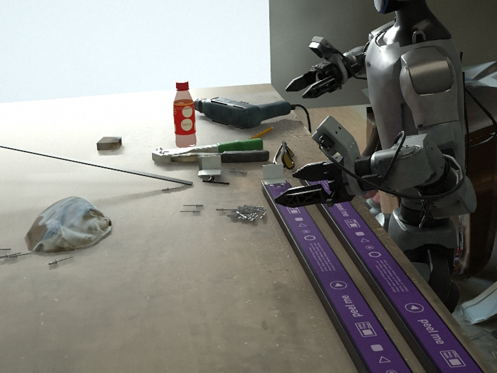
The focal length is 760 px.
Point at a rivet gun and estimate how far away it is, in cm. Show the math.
Location: (236, 155)
Opposite edges: (152, 156), (256, 150)
Apparent size = √((256 − 152)² + (156 − 150)²) = 104 px
Real size ≈ 24.6 cm
Depth = focal length × real size ÷ apparent size = 760 × 24.6 ÷ 104 = 179.8 cm
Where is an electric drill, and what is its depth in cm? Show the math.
Location: (222, 114)
Opposite edges: (199, 111), (282, 115)
Apparent size = √((282 − 199)² + (115 − 111)²) = 83 px
Real size ≈ 24.1 cm
Depth = focal length × real size ÷ apparent size = 760 × 24.1 ÷ 83 = 220.7 cm
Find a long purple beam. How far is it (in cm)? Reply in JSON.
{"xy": [374, 347], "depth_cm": 96.1}
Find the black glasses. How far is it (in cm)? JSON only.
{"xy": [287, 160], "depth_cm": 169.2}
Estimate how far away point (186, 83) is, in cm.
182.6
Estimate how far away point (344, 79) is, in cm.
164.9
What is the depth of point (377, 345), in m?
0.965
